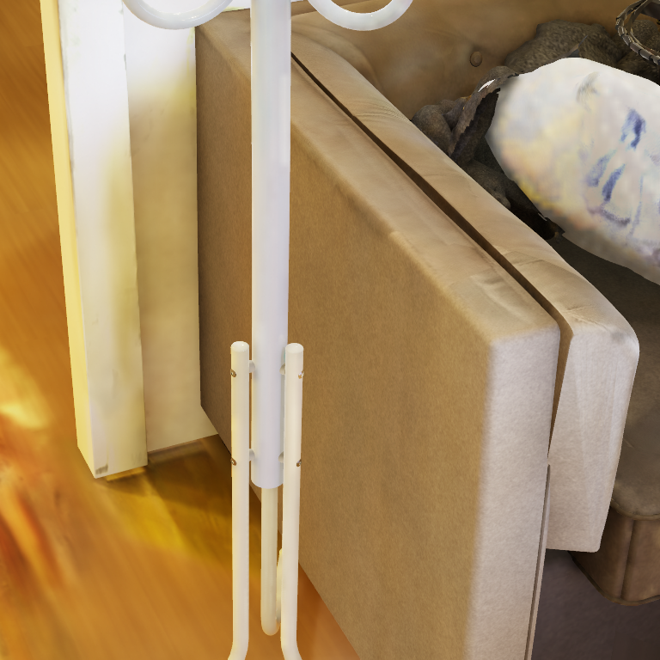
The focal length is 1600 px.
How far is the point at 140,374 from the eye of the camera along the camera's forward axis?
7.537 feet

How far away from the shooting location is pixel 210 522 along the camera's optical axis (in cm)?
228.9

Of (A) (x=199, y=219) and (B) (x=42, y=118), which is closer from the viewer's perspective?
(A) (x=199, y=219)

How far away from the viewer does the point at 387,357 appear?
1700 mm

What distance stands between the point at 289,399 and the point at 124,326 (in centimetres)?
57.2

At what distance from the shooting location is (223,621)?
6.965 ft

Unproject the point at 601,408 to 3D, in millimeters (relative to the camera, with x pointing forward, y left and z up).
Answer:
(1538, -260, -75)

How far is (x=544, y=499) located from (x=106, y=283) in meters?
0.822

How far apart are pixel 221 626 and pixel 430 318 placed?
0.715 meters

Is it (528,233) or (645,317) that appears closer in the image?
(528,233)

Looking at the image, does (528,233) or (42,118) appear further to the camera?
(42,118)

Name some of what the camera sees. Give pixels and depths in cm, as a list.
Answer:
- white coat stand [272, 116]: 155.1 cm

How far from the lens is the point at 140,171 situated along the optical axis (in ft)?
7.083

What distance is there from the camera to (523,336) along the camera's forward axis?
1475 millimetres

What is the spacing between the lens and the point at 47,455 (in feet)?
7.901

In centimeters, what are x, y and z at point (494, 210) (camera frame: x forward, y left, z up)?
(165.7, -17.0, 12.4)

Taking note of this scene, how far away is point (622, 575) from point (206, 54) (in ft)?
2.788

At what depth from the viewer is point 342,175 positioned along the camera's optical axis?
5.656ft
